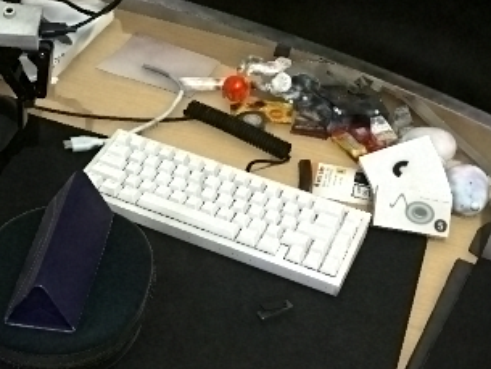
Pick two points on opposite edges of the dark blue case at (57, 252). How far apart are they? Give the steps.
Real size ≈ 6.8 cm
Endpoints: (32, 242), (97, 268)
Size in the image = √((97 - 32)² + (268 - 242)²) = 70 px
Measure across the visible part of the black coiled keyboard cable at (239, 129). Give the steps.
Real size ≈ 14.9 cm
Endpoints: (188, 105), (289, 152)
Size in the image = √((289 - 188)² + (152 - 105)²) = 111 px
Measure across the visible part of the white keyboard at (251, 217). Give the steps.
Real size ≈ 31.8 cm
Endpoints: (91, 160), (355, 255)
Size in the image = √((355 - 91)² + (255 - 160)²) = 281 px
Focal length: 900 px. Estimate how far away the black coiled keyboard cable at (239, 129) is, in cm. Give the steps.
Distance = focal length · real size / size in the image = 900 · 14.9 / 111 = 120.8 cm
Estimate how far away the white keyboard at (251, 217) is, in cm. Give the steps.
Distance = focal length · real size / size in the image = 900 · 31.8 / 281 = 101.9 cm
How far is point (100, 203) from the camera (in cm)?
88.1
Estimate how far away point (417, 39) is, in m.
1.07
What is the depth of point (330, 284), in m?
0.93
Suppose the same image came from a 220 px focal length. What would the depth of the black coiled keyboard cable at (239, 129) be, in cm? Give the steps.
Distance = focal length · real size / size in the image = 220 · 14.9 / 111 = 29.5 cm
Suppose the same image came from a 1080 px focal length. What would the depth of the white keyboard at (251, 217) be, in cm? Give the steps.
Distance = focal length · real size / size in the image = 1080 · 31.8 / 281 = 122.2 cm
